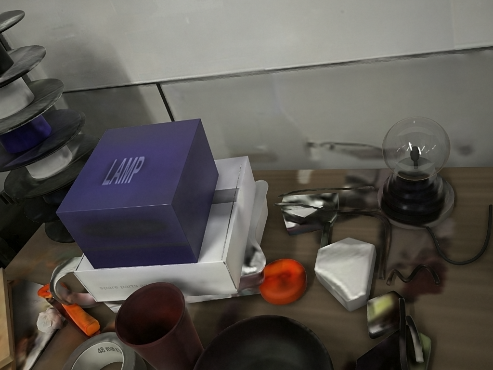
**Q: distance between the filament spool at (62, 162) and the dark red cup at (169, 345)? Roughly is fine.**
48 centimeters

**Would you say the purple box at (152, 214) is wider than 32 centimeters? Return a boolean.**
false

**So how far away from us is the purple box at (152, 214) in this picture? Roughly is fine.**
48 centimeters

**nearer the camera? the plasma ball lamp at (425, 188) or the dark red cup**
the dark red cup

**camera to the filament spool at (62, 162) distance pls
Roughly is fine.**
82 centimeters

